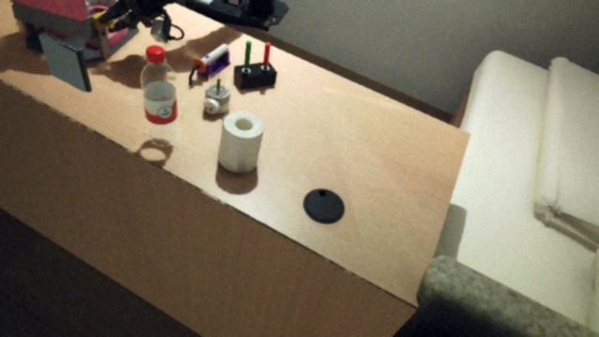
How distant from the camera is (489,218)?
113.9 cm

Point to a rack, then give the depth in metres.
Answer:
[253, 74], 0.976 metres

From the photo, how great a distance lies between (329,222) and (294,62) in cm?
54.6

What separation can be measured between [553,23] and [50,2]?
1.97 metres

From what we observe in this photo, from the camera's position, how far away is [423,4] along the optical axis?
2008 mm

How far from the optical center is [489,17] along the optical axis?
1.91 m

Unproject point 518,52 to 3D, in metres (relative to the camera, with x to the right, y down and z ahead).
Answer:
(1.073, -0.567, 1.944)

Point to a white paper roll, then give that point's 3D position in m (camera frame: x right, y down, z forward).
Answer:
[246,151], at (-0.101, -0.033, 0.759)

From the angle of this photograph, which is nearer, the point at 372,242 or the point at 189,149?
the point at 372,242

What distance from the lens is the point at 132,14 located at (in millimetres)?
925

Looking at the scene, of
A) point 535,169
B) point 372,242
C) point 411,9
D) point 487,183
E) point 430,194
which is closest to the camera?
point 372,242

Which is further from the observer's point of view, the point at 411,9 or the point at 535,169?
the point at 411,9

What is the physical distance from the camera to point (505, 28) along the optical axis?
1.90m

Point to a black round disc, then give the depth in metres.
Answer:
(318, 204), 0.777 metres

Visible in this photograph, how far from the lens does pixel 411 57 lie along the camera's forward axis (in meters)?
2.21

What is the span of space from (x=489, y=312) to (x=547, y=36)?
68.04 inches

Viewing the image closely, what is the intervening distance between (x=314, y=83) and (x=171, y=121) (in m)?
0.43

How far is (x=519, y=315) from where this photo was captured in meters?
0.60

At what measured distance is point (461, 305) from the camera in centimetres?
61.5

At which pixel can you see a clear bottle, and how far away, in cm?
(155, 107), 73.3 cm

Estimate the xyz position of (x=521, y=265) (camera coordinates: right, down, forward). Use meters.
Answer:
(0.586, 0.255, 1.044)
